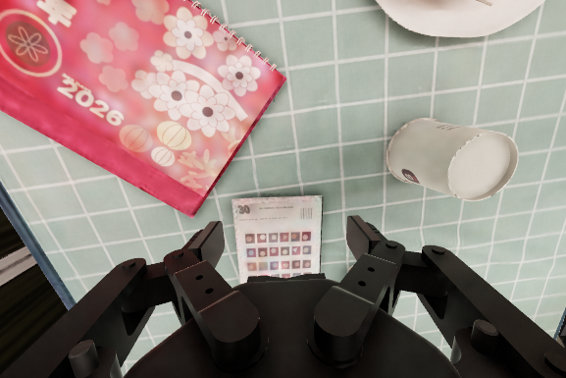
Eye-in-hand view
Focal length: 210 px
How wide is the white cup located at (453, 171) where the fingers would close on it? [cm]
That'd be about 5.8 cm.
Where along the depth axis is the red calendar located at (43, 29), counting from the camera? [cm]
16.9 cm.
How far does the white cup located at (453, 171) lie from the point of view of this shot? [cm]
The white cup located at (453, 171) sits about 16.3 cm away.
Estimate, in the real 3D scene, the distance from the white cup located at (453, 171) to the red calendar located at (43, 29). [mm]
They're about 347 mm apart.
